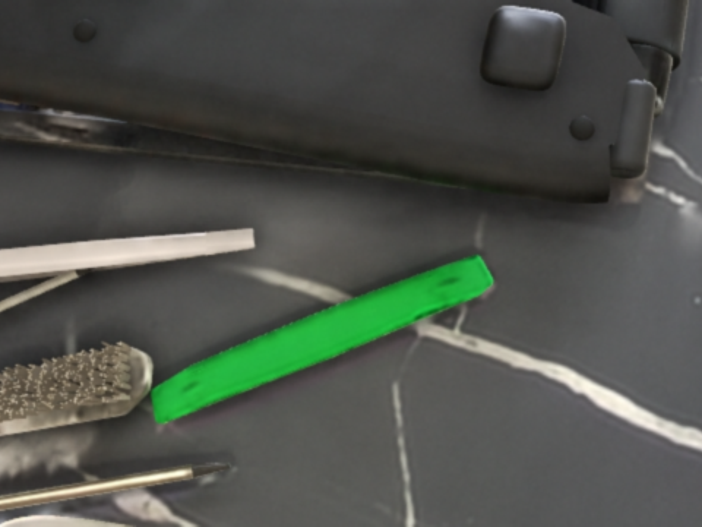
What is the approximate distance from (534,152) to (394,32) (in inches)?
1.70

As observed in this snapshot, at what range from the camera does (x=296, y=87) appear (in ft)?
0.780

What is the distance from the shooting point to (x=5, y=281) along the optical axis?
0.263m

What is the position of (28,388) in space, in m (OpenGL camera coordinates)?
(-0.076, -0.030, -0.244)

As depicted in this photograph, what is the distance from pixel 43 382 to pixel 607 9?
162 millimetres

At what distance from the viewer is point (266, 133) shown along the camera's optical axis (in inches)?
9.46

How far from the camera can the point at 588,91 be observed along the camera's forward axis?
232mm

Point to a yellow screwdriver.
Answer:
[139, 482]

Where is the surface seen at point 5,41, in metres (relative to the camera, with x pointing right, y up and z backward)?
(-0.083, 0.053, -0.246)

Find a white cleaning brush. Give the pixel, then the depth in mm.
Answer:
(66, 382), 243 mm

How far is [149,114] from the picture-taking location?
0.802 ft

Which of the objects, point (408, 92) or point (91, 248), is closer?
point (408, 92)

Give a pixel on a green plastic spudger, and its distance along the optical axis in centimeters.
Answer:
(366, 324), 25.4 centimeters

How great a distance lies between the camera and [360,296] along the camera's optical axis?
0.255 meters

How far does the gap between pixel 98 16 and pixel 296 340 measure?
0.091 m

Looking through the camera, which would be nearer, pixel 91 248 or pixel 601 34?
pixel 601 34

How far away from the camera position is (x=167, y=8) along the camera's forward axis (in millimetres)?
244

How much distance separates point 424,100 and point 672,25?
6.6 centimetres

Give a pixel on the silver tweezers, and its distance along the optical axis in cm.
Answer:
(160, 249), 25.9 cm

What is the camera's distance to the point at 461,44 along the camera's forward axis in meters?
0.236
